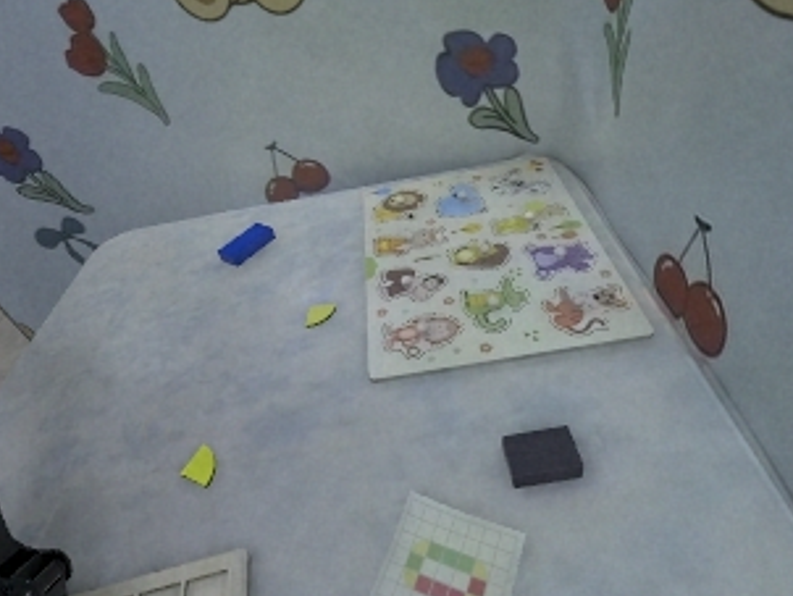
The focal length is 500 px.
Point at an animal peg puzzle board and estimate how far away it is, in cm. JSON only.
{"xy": [510, 347], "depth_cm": 39.9}
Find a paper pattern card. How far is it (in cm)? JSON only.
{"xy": [447, 550], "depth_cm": 29.8}
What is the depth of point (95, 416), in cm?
43.4
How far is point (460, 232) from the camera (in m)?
0.528
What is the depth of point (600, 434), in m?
0.336
